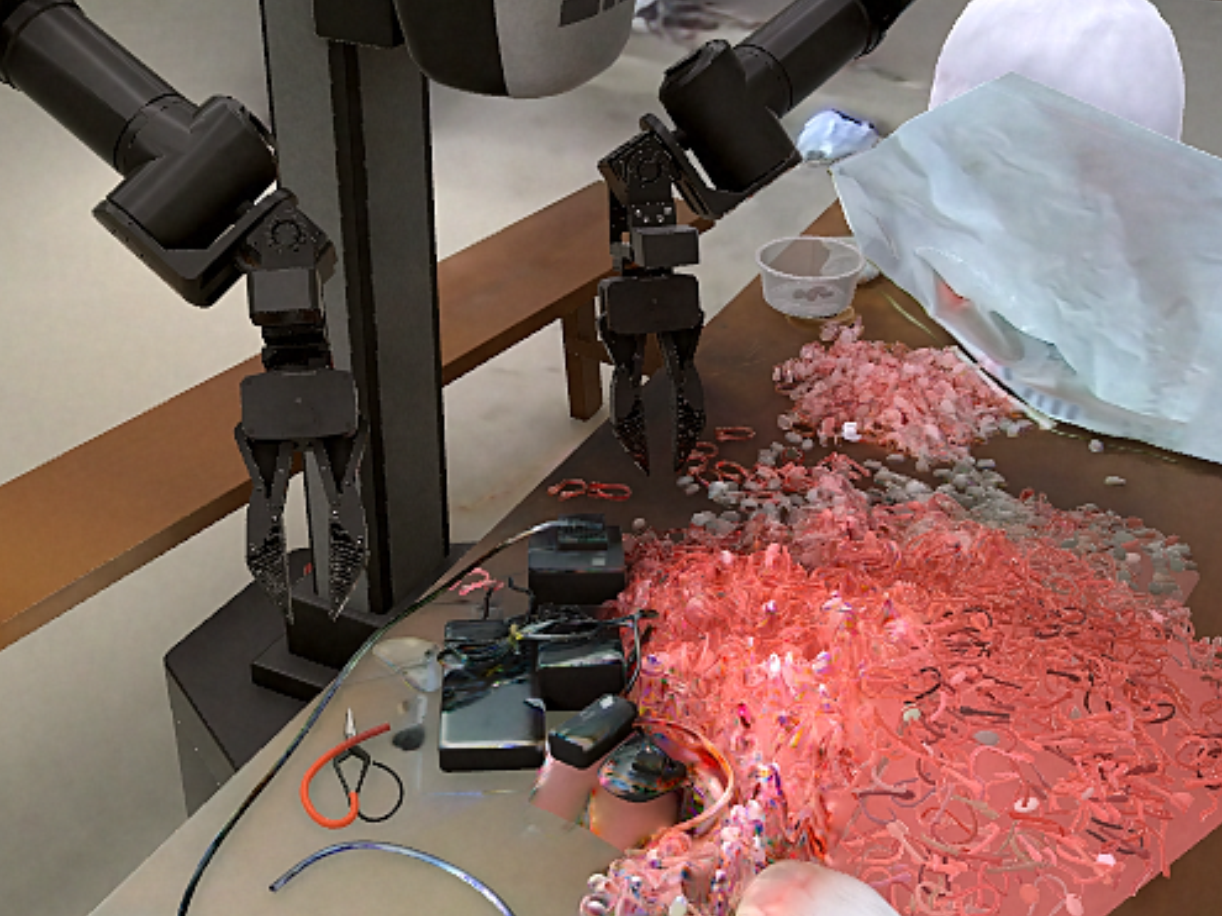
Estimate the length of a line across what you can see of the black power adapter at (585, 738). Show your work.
Actual size: about 7.1 cm
Edge pixels: (555, 758), (636, 705)
Size in pixels = sqrt((636 - 555)^2 + (758 - 705)^2) = 97 px
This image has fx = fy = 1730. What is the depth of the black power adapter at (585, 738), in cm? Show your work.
Distance = focal length * actual size / size in pixels = 1730 * 7.1 / 97 = 126.6 cm
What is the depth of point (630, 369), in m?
1.50
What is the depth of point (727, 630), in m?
1.29
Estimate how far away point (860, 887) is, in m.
1.10
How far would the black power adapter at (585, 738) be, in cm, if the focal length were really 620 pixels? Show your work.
Distance = focal length * actual size / size in pixels = 620 * 7.1 / 97 = 45.4 cm
